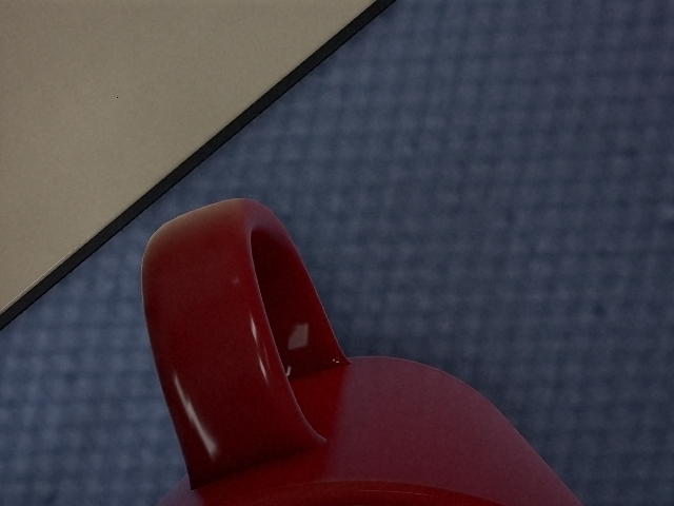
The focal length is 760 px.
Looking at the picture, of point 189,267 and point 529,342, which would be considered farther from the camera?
point 529,342

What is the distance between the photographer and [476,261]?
15.3 centimetres

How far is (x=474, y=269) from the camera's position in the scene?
153 mm

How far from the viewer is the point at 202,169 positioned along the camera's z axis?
156 mm

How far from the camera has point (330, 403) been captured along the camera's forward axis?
0.319 ft

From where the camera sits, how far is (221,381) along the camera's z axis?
7.1 centimetres

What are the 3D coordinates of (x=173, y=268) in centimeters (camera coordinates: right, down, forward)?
(-1.6, 0.2, 7.6)

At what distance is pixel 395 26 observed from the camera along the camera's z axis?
15.4 cm

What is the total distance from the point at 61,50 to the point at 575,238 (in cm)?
10.9

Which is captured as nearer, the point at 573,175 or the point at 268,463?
the point at 268,463

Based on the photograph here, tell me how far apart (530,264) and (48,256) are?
0.10 meters

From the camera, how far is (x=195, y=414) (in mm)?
71

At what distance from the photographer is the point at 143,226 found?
15.7cm

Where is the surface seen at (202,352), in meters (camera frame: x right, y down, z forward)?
(-0.013, 0.009, 0.072)

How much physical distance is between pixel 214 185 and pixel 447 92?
51 mm

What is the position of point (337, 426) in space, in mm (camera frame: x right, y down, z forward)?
(0, 19, 82)

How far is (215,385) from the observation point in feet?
0.23

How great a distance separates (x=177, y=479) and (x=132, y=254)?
0.154 ft

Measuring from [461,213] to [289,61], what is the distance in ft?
0.15

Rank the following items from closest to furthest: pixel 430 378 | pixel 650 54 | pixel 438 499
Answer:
pixel 438 499, pixel 430 378, pixel 650 54

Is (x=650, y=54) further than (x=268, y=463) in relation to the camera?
Yes

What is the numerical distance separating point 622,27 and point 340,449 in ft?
0.38

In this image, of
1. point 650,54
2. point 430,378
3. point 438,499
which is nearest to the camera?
point 438,499
